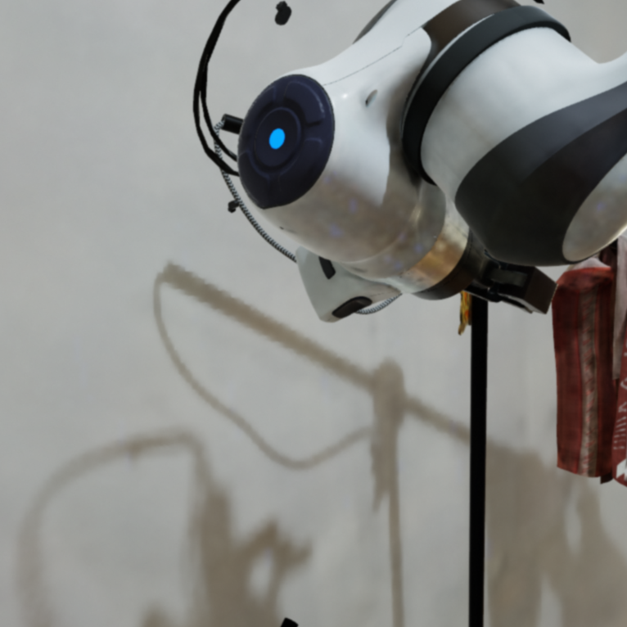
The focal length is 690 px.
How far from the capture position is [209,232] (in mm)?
794

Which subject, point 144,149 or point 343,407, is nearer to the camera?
point 144,149

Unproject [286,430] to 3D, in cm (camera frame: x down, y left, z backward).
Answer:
(15.4, 3.6, -89.7)

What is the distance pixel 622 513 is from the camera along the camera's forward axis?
1.525 meters

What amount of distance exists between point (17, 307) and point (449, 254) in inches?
17.00

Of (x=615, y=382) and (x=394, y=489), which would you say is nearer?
(x=615, y=382)

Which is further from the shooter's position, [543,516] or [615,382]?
[543,516]

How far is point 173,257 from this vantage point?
2.518ft

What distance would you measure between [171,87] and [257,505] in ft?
1.701

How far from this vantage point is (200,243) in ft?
2.582

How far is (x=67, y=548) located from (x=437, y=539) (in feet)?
2.063

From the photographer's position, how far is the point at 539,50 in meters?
0.338

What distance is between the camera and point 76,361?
70.8 centimetres

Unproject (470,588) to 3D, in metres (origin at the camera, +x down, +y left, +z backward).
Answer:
(0.357, -0.203, -0.892)

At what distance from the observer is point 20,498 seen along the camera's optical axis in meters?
0.684

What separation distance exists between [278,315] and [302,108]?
0.531 m

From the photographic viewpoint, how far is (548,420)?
4.242 feet
